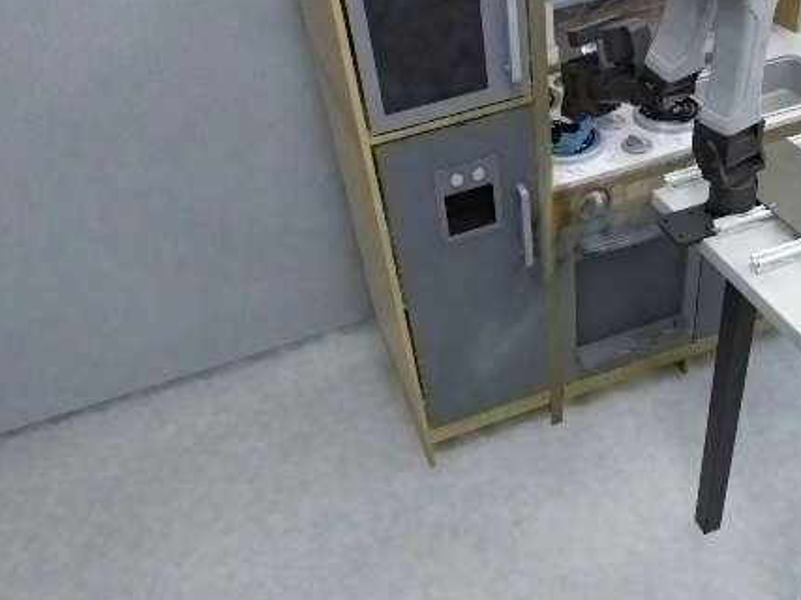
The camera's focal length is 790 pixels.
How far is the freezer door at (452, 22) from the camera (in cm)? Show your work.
Actual span ≈ 25.1 cm
Opposite edges: (352, 44), (524, 8)
Apparent span = √((524 − 352)² + (44 − 8)²) = 176 px
Depth = focal length × actual span ÷ apparent span = 790 × 25.1 ÷ 176 = 112.7 cm
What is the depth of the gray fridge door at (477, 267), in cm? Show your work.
Actual span ≈ 25.6 cm
Opposite edges: (401, 283), (541, 254)
Apparent span = √((541 − 401)² + (283 − 254)²) = 143 px
Depth = focal length × actual span ÷ apparent span = 790 × 25.6 ÷ 143 = 141.4 cm
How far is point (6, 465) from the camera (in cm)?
178.6
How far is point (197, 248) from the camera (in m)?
1.71
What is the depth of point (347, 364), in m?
1.91
